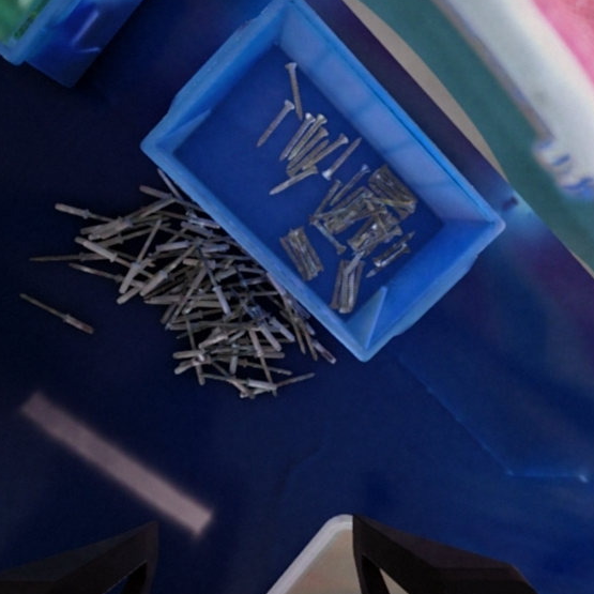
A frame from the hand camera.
how far left or right do the fingers have to go to be in line with the blue bin located at x=218, y=100
Use mm. left 22 mm
What distance is the spot at pixel x=344, y=101 from the robot's fingertips, in mm? 201 mm
The spot at pixel x=509, y=295: lateral and vertical shift needed to align the TCP, in mm? right 153 mm; up 88 mm
So is the spot at pixel x=214, y=550 left of the fingers, or right of them? left
In the direction the gripper is pointing, how far off is the blue bin located at x=218, y=100, in mm? 51 mm
For this image, determine the depth of the spot at pixel x=214, y=550. Use mm. 261 mm
